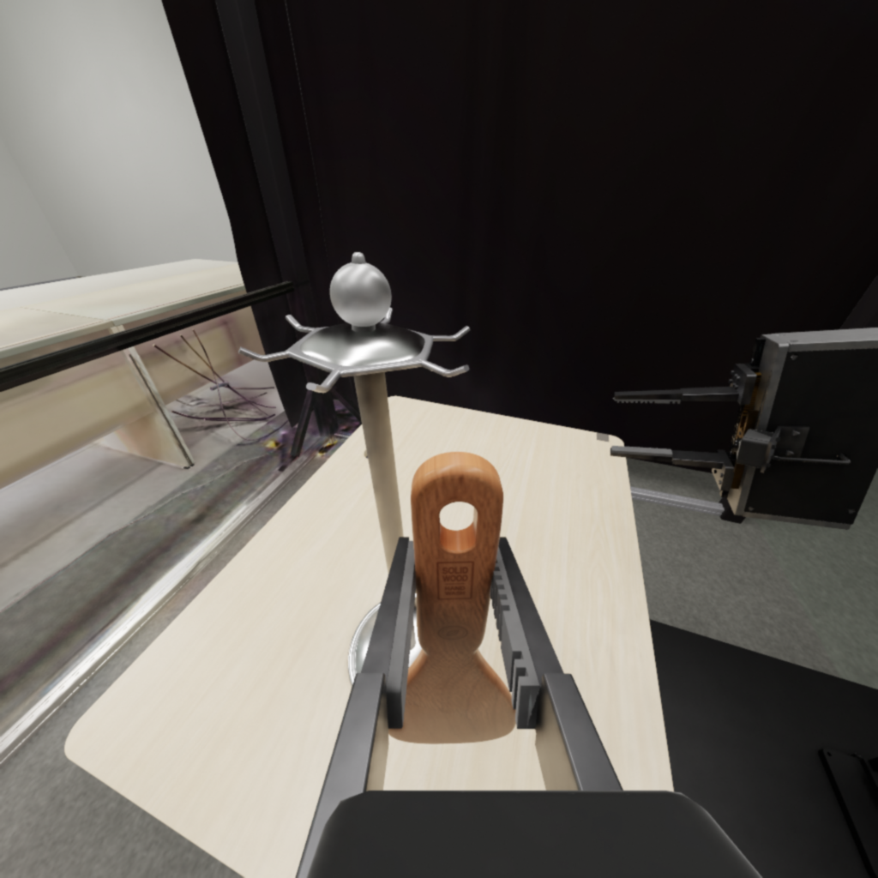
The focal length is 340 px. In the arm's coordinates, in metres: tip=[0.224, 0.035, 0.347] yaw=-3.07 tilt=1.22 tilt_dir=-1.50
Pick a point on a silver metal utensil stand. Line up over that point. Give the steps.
Silver metal utensil stand: pixel (380, 344)
Where the gripper would land: (441, 778)
Offset right in the picture ≈ -0.036 m
Offset up in the picture ≈ 0.099 m
Picture right, in the arm's axes = (cos(yaw), sin(yaw)) = (cos(-3.07), sin(-3.07)) = (-0.997, -0.072)
Picture up, in the arm's axes = (-sin(yaw), cos(yaw)) = (0.072, -0.997)
Move = offset right * picture right + offset up * picture up = -0.036 * (-0.997, -0.072) + 0.099 * (0.072, -0.997) = (0.043, -0.096) m
Goal = tip + move = (0.224, 0.035) + (0.043, -0.096) = (0.267, -0.061) m
Length of the move = sqrt(0.043^2 + (-0.096)^2) = 0.105 m
Lined up already (within 0.02 m)? 0.105 >= 0.02, so no
